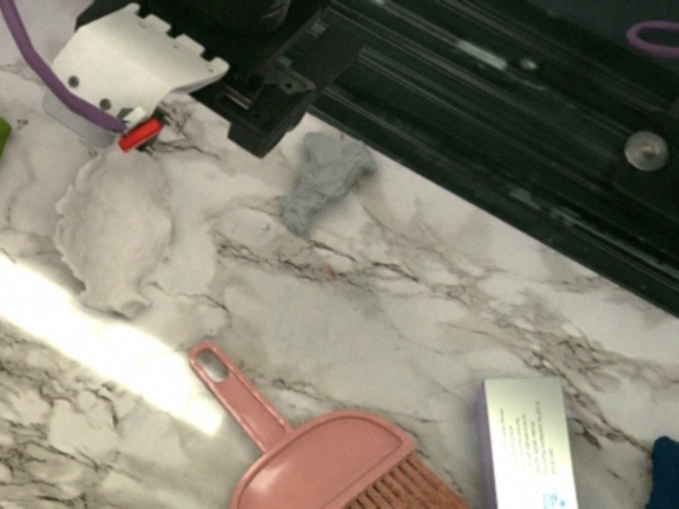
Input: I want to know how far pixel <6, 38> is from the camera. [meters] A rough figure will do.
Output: 1.03
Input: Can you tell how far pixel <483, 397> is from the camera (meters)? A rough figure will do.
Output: 0.90
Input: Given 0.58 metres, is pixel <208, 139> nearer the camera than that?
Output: no
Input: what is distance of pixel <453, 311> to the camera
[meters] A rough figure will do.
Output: 0.96
